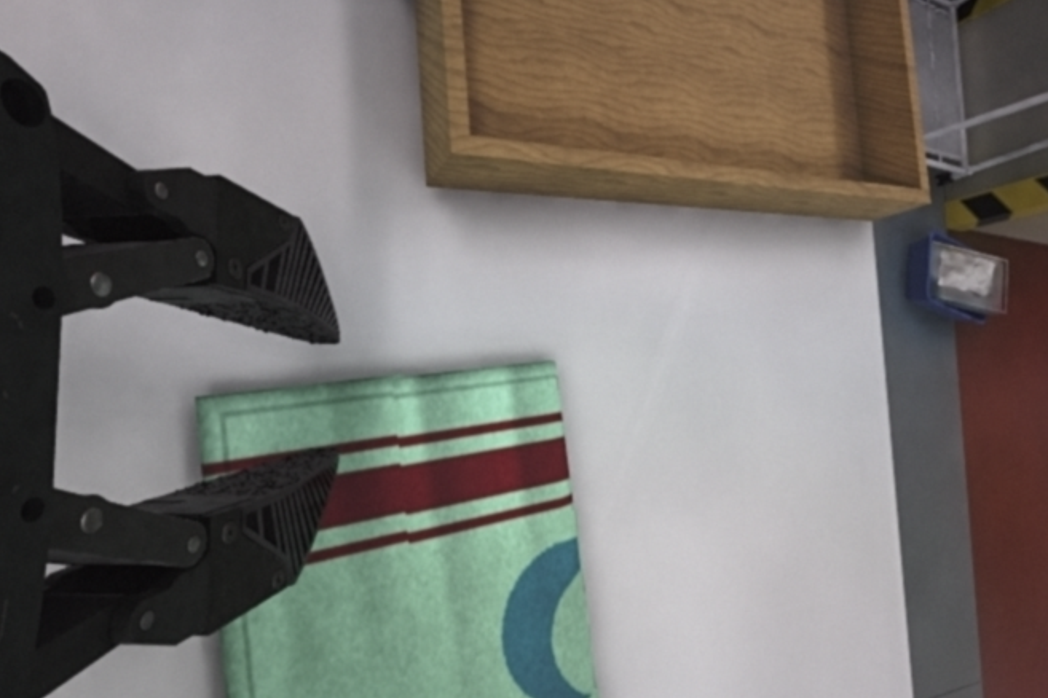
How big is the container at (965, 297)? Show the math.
True size ~ 30.5 cm
Edges: (907, 259), (1006, 300)
Size in pixels = sqrt((1006 - 907)**2 + (300 - 259)**2) = 107 px
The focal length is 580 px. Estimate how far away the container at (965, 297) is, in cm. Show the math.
Distance = focal length * true size / size in pixels = 580 * 30.5 / 107 = 165.3 cm
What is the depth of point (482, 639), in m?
0.239
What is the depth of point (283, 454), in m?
0.213
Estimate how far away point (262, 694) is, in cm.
20.4
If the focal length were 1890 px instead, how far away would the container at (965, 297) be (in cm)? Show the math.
Distance = focal length * true size / size in pixels = 1890 * 30.5 / 107 = 538.7 cm
